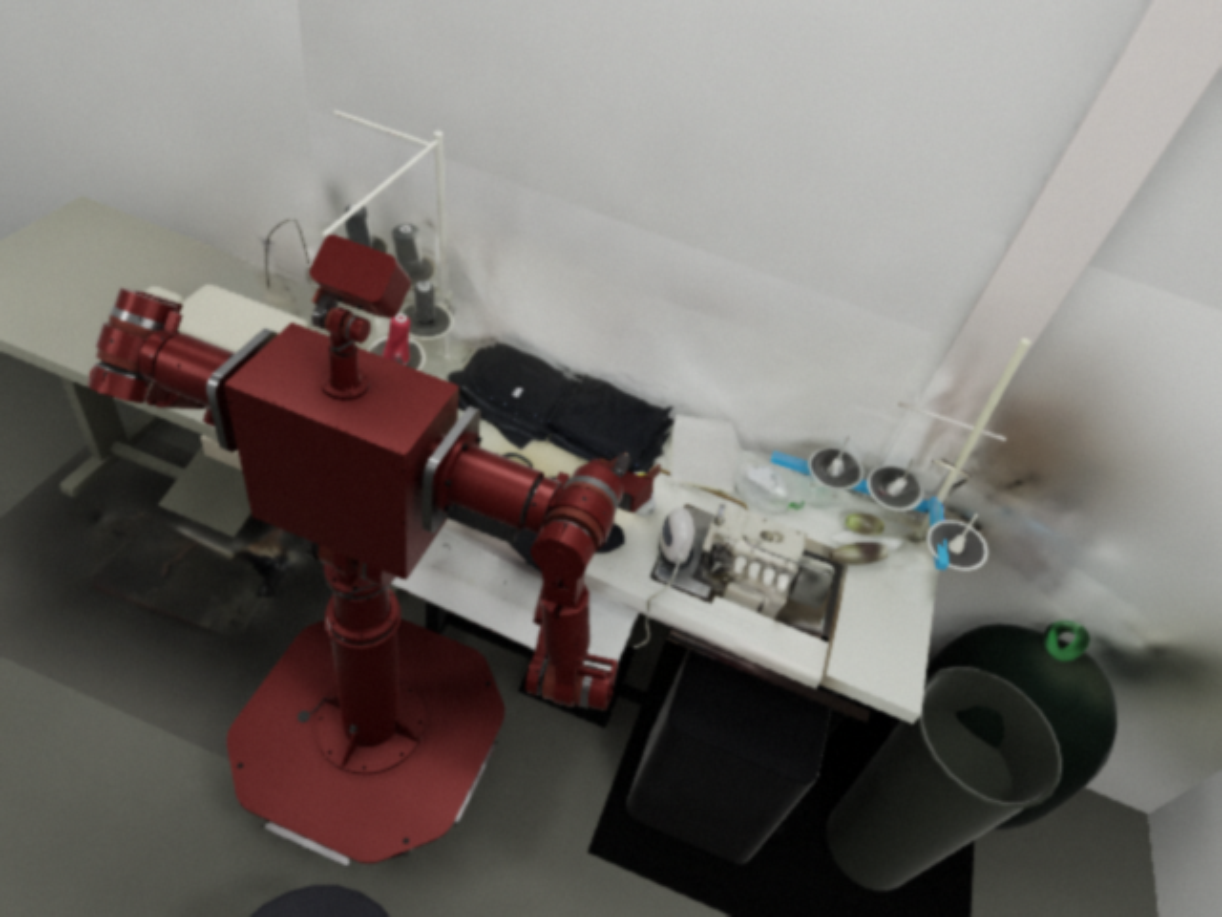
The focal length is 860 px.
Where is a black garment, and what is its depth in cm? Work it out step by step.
Pixel: (529, 369)
Endpoints: (481, 363), (561, 397)
Size in pixels = √((561 - 481)² + (397 - 363)²) = 87 px
Physical size ≈ 20.8 cm
Depth = focal length × physical size / size in pixels = 860 × 20.8 / 87 = 205.6 cm
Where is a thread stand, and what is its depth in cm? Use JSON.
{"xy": [835, 474], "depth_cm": 190.6}
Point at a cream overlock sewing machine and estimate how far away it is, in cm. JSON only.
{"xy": [766, 545], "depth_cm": 174.5}
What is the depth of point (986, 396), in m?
1.773
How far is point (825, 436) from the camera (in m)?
2.011
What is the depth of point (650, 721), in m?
2.410
